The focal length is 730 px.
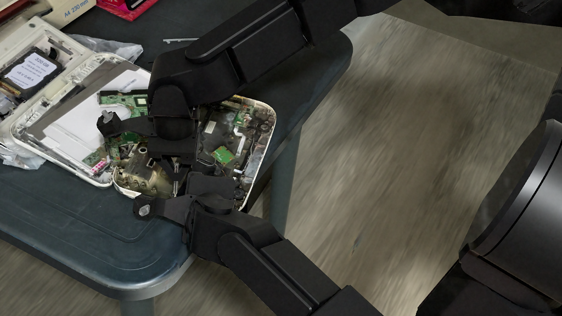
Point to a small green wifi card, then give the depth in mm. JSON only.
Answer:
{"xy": [226, 158], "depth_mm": 1204}

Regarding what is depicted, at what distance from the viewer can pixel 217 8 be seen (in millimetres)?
1536

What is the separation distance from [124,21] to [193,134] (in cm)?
55.6

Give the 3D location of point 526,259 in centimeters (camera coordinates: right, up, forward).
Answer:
(17.8, -7.4, 52.9)

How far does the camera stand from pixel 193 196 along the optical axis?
102.9 centimetres

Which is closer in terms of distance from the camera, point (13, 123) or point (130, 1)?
point (13, 123)

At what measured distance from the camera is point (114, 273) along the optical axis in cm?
103.4

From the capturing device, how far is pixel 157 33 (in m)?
1.454

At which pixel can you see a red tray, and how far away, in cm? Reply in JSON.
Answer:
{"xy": [129, 14], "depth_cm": 148.8}

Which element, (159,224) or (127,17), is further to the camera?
(127,17)

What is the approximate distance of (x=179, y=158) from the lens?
1202mm

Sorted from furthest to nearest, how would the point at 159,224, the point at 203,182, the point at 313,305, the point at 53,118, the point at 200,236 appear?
the point at 53,118 → the point at 159,224 → the point at 203,182 → the point at 200,236 → the point at 313,305

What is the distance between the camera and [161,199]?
102.4 cm

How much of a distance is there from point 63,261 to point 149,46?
529 millimetres

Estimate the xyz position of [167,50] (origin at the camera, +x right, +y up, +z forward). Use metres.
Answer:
(-0.221, 0.209, 1.417)

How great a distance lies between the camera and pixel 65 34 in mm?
1349

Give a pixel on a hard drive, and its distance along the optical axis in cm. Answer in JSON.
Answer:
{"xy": [34, 63], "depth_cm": 127.1}

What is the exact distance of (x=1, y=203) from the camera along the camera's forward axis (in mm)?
1109

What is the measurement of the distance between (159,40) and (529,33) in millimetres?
1704

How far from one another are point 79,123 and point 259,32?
41.7cm
